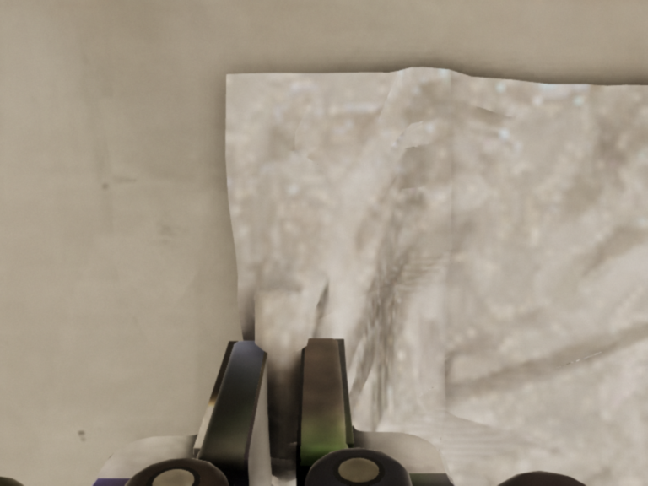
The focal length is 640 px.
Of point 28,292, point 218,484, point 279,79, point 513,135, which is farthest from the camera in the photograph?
point 28,292

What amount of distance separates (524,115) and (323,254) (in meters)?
0.057

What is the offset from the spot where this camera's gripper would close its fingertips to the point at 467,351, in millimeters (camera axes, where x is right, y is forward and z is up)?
(42, 43, -1)

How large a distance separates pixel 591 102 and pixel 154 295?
0.372 ft

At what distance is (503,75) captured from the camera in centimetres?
14.8

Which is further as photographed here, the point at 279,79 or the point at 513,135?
the point at 513,135

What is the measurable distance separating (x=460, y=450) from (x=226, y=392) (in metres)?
0.099

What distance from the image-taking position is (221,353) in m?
0.169

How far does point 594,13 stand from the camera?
144 millimetres

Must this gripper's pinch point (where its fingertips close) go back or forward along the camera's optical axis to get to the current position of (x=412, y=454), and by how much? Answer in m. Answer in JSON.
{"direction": "back", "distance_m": 0.034}

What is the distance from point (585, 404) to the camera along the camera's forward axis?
17.1 centimetres

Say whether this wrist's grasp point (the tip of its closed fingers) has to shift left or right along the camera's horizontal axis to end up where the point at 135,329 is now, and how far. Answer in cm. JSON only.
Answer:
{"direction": "left", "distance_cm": 4.3}

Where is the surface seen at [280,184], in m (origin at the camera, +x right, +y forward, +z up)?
(-0.008, 0.120, 0.011)

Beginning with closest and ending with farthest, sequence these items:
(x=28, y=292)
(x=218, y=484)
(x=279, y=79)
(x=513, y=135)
1. (x=218, y=484)
2. (x=279, y=79)
3. (x=513, y=135)
4. (x=28, y=292)

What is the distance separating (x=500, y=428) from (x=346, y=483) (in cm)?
11.0

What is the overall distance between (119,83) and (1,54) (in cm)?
2.6

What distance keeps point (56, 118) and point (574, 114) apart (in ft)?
0.386

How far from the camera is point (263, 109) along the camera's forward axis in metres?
0.118

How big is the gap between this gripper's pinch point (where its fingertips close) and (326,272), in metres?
0.022

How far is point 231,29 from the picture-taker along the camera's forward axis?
143 millimetres

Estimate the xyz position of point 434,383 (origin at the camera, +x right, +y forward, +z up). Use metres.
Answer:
(0.027, 0.156, -0.034)

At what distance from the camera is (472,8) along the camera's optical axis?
0.470 ft

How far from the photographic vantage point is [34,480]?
181 mm

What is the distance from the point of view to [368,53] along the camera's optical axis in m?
0.146

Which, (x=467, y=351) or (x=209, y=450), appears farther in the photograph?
(x=467, y=351)

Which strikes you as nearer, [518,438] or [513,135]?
[513,135]

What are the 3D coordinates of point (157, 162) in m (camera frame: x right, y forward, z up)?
(-0.039, 0.153, 0.019)
